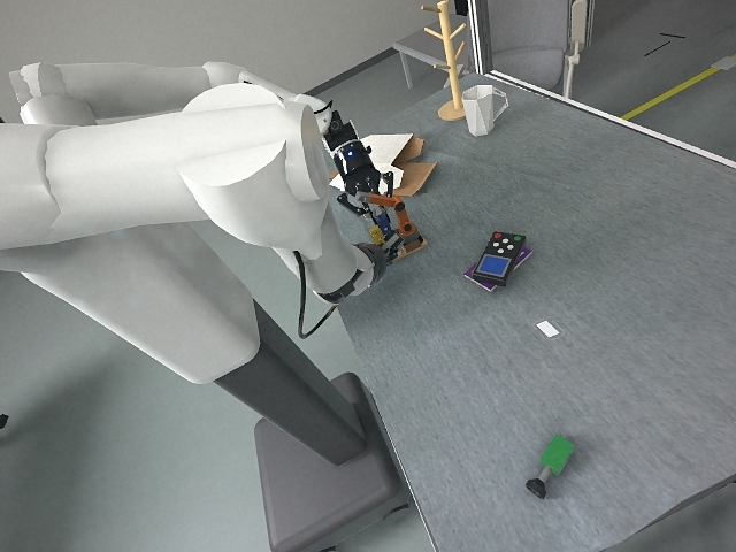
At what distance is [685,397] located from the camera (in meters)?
0.454

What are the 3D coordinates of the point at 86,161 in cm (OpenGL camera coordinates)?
(-18.2, 7.4, -23.7)

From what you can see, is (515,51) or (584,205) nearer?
(584,205)

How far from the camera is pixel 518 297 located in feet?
2.043

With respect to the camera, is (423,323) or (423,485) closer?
(423,485)

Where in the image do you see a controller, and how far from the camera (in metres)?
[489,266], 0.652 metres

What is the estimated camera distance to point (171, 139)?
229 millimetres

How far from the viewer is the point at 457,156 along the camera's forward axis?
3.099 ft

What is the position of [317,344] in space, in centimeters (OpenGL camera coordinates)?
(-25.4, -34.8, -186.4)

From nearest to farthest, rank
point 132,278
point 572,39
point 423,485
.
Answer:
point 423,485, point 132,278, point 572,39

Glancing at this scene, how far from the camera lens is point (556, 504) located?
0.430 meters

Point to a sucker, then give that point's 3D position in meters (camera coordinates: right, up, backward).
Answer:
[556, 466], at (0.223, -0.225, -0.434)

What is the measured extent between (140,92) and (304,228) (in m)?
0.609

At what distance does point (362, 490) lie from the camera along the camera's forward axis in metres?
1.124

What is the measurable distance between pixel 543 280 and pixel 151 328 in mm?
654

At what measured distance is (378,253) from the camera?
57.0 centimetres

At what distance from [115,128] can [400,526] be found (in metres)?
1.402

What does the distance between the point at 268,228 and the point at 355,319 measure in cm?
47.1

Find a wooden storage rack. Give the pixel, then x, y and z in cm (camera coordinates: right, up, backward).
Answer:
[453,106], at (25.8, 51.1, -110.5)

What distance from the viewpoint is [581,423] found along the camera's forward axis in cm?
47.3
